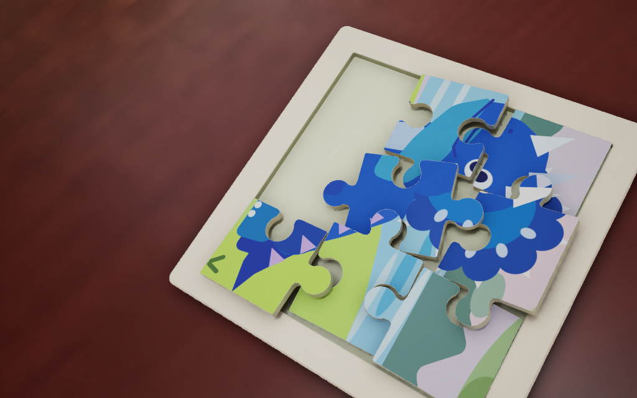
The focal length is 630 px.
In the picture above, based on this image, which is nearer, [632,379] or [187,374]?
[632,379]

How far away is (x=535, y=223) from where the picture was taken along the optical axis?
0.566 feet

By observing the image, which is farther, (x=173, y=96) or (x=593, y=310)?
(x=173, y=96)

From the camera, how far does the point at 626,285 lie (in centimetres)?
17.1

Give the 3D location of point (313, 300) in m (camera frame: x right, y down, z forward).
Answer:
(-0.002, 0.029, 0.182)

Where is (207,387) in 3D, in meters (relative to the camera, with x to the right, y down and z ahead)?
(-0.033, 0.055, 0.186)

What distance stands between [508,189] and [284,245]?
68 mm

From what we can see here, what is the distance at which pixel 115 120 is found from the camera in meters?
0.24

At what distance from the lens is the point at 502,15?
0.22 m

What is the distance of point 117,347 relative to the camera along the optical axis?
198 millimetres

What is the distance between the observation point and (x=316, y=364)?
0.574 ft

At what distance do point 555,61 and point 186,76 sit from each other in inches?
5.20

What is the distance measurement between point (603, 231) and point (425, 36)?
3.61 inches

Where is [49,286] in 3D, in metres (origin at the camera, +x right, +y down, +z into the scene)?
(-0.091, 0.030, 0.214)

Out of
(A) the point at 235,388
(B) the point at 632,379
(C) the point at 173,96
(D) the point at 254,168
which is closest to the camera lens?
(B) the point at 632,379

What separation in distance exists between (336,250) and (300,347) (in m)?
0.03

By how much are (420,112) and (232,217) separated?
70mm

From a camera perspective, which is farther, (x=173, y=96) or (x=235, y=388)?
(x=173, y=96)

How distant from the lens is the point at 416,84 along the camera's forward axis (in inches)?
8.28

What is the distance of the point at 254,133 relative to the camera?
0.22 metres

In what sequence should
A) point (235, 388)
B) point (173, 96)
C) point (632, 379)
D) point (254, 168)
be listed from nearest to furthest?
point (632, 379), point (235, 388), point (254, 168), point (173, 96)

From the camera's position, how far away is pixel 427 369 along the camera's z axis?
165 millimetres

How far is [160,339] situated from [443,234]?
9.2cm
